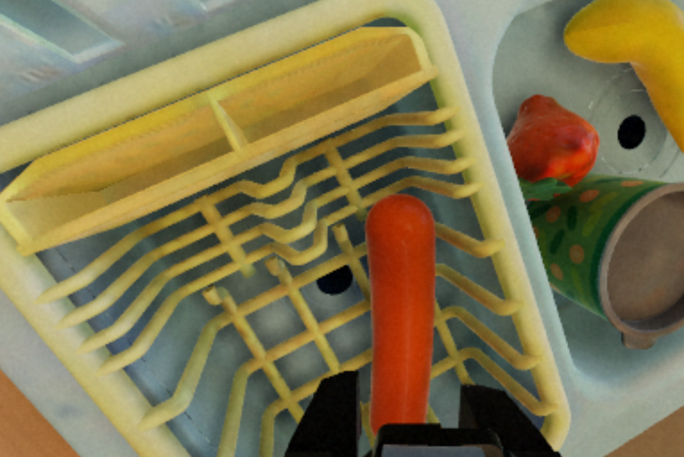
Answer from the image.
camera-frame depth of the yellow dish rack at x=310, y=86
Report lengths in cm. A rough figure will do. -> 13 centimeters.
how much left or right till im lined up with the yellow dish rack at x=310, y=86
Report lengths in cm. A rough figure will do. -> About 3 centimeters to the left, I think.
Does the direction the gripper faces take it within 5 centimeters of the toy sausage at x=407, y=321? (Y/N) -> Y
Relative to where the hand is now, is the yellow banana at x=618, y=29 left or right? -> The yellow banana at x=618, y=29? right.
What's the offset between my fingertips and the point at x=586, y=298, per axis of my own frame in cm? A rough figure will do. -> Travel 8 centimeters to the right, 2 centimeters up and 4 centimeters forward.
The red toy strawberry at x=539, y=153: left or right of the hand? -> The answer is right.
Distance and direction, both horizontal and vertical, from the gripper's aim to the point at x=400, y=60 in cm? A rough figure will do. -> Translate 0 centimeters to the left and 11 centimeters up.
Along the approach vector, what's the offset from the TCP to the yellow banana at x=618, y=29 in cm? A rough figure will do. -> Looks like 6 centimeters.
